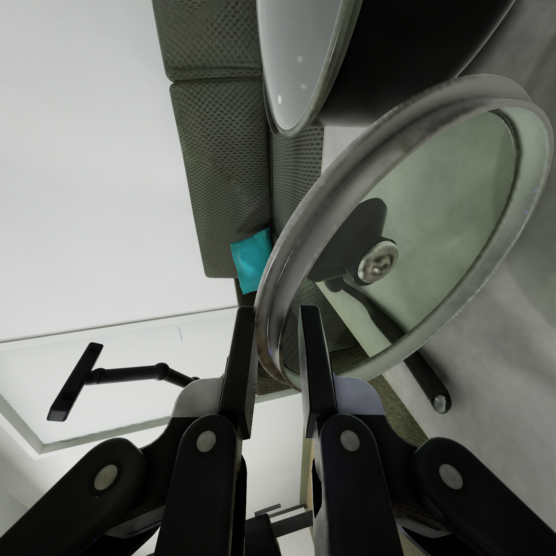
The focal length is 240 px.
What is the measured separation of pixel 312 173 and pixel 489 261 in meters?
0.52

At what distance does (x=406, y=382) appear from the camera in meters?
0.28

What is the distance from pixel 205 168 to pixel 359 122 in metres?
0.91

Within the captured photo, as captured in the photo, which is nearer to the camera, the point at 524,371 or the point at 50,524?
the point at 50,524

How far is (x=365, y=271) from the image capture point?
0.12 meters

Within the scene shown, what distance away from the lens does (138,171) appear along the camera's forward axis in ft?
3.60

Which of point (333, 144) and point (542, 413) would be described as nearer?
point (542, 413)

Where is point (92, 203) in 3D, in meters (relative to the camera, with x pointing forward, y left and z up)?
(1.109, 0.860, 0.347)

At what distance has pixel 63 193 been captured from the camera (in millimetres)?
1068

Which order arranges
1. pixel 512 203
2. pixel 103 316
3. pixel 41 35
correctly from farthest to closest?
pixel 103 316 > pixel 41 35 > pixel 512 203

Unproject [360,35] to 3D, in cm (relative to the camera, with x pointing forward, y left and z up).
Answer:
(13.1, -4.5, 13.3)

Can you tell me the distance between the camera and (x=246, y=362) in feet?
0.22

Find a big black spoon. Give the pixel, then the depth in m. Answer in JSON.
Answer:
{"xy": [435, 386], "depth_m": 0.215}

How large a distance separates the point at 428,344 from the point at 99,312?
161.8 centimetres

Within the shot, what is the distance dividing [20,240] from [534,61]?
65.16 inches

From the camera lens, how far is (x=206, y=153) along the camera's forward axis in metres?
0.95

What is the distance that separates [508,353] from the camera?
0.553ft

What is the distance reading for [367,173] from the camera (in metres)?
0.06
